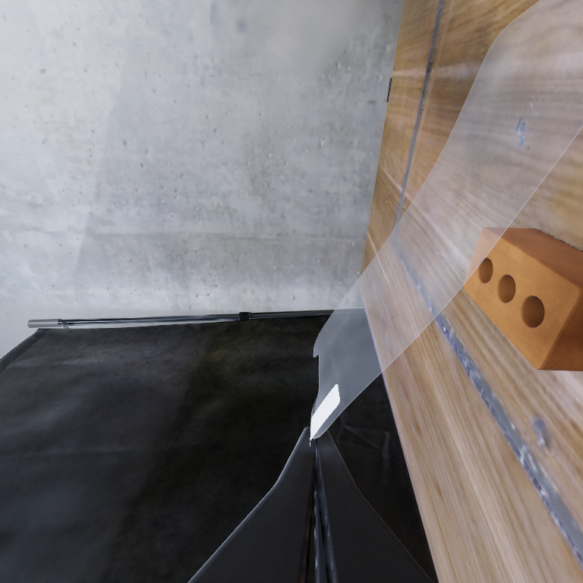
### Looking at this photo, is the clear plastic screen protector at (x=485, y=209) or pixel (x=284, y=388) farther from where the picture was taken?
pixel (x=284, y=388)

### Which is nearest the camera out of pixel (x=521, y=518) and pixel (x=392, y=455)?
pixel (x=521, y=518)

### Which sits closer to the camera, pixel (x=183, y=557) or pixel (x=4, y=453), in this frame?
pixel (x=183, y=557)

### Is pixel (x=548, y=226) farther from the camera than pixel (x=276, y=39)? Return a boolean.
False

